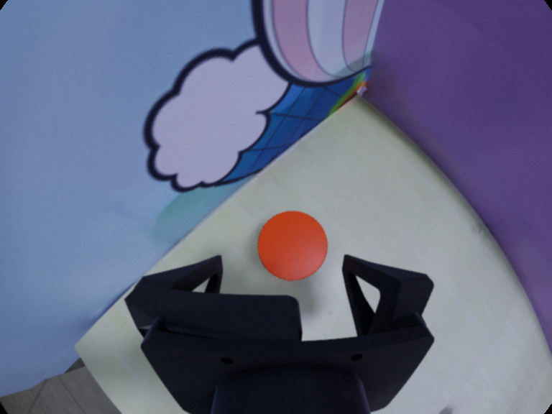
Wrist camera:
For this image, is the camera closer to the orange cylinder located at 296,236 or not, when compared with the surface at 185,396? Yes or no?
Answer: No
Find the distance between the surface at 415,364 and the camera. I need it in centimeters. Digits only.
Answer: 6.4
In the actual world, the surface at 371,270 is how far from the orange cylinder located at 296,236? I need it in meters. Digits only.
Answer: 0.065
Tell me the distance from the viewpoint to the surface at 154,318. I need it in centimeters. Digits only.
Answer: 7.2
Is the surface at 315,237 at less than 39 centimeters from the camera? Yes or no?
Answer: Yes
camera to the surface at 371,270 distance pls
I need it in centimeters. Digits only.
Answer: 11.5
